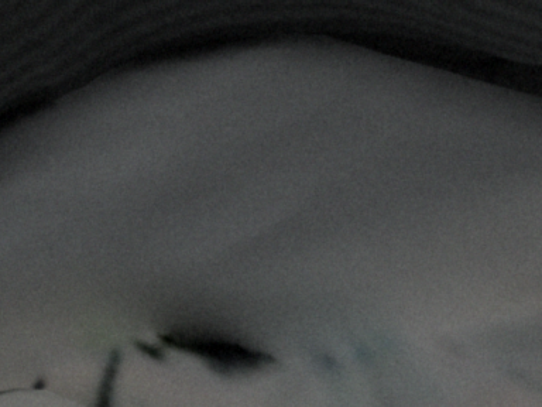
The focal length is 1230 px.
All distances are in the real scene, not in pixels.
**How far is point (290, 69) to point (223, 4)? Roughly is fine.**
6 cm

**Would you say point (106, 256) sits under 160 cm away from the camera? Reply YES or NO.**
YES

**Quick one: depth of point (287, 127)? Roughly is fine.**
71 cm

**the depth at point (223, 4)? Roughly is fine.**
71 cm

**the depth at point (290, 69)? Roughly is fine.**
73 cm

**Taking depth into account, what's the distance between point (106, 256) and point (109, 16)? Roughly is fine.**
13 cm

